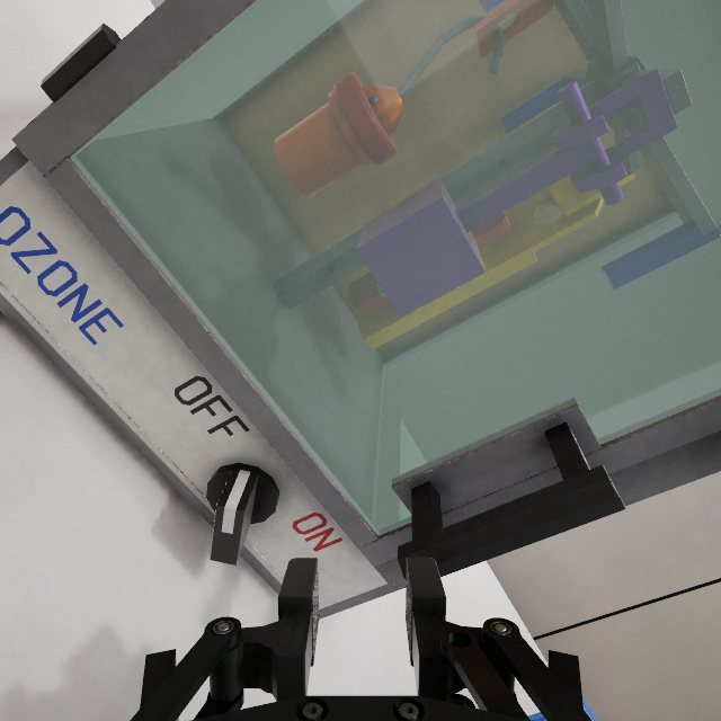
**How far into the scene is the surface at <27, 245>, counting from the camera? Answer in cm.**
Roughly 17.0 cm

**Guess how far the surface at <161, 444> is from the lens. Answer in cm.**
Roughly 20.3 cm

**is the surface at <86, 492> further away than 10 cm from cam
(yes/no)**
Yes

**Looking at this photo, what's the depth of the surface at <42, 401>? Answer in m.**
Roughly 0.181 m

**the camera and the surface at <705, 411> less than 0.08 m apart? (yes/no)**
No

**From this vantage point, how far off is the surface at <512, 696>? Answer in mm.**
Roughly 94 mm

